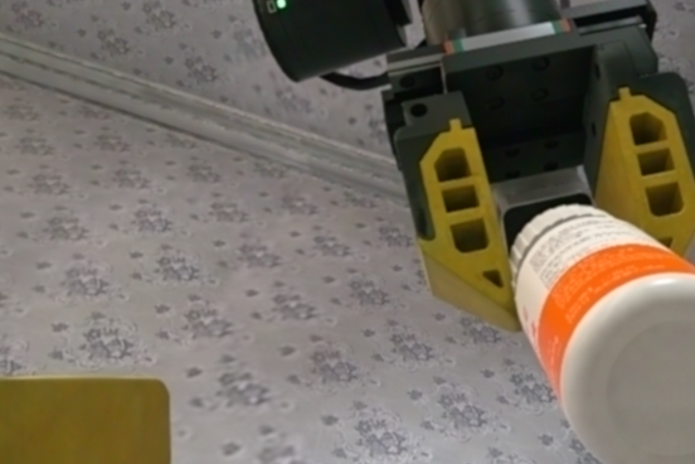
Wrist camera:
> The white pill bottle at <612, 295> is on the left or the right of the end effector?
right
> Tell me if the spot at <380, 1> is further right than the fingers.
No
> In the tool frame, what's the up-or-down component of the offset to the spot at <380, 1> from the tool axis in mm? Just the number. Use signs: + is up.
95
